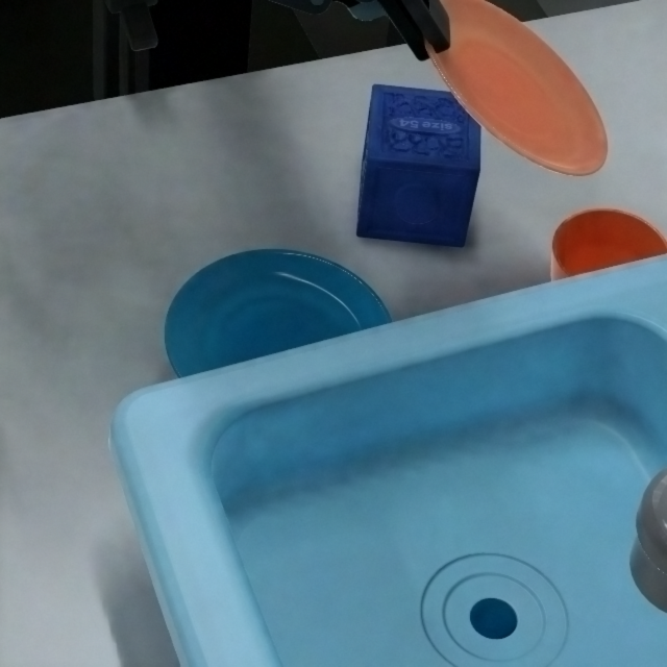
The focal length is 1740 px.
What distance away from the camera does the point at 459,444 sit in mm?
720

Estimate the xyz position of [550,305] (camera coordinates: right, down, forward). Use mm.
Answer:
(87, -11, 695)

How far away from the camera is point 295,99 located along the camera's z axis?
909 mm

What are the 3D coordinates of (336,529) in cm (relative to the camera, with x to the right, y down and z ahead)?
(0.1, 7.8, 69.0)

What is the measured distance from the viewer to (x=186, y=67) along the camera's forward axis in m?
1.156

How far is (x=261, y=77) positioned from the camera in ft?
3.013

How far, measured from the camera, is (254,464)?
2.235 feet

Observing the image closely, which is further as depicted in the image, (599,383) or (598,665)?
(599,383)

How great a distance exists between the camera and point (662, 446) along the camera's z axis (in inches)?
28.24

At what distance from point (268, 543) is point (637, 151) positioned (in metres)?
0.337

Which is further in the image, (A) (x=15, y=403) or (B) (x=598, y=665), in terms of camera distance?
(A) (x=15, y=403)

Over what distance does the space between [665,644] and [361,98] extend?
1.191ft

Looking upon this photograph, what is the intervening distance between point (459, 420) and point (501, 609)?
0.082 metres

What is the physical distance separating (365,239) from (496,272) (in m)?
0.066

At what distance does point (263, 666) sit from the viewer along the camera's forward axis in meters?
0.582

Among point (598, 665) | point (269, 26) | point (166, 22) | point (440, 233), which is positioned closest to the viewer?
point (598, 665)

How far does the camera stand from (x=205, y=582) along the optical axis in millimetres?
601
